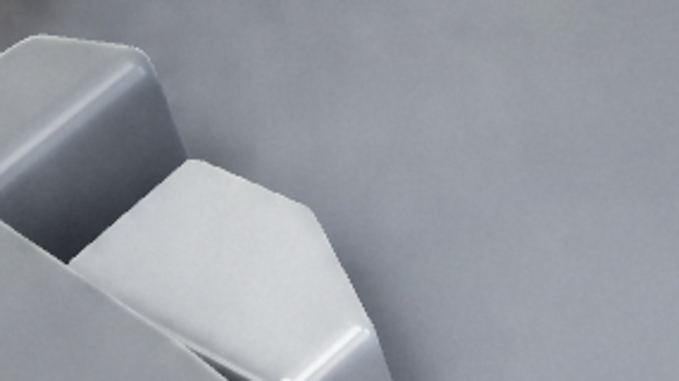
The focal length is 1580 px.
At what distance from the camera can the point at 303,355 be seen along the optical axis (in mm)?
145

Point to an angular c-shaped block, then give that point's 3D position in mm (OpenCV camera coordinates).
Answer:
[3, 365], at (-30, 16, 142)

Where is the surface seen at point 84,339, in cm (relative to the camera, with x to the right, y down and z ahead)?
(-2.3, 1.3, 14.2)

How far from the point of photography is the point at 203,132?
0.207m

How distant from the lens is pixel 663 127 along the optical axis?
0.592 ft

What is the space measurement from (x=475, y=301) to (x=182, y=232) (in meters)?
0.032

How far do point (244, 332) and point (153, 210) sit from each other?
26mm

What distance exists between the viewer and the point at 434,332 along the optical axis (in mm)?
163

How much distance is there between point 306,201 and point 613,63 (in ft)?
0.138

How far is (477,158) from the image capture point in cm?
18.5

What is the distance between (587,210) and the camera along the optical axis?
0.172 m

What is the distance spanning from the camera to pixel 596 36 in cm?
20.0

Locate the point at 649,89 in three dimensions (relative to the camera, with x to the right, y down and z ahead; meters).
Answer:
(0.037, -0.012, 0.187)

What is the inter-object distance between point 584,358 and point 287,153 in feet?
0.189

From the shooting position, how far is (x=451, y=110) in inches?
7.68
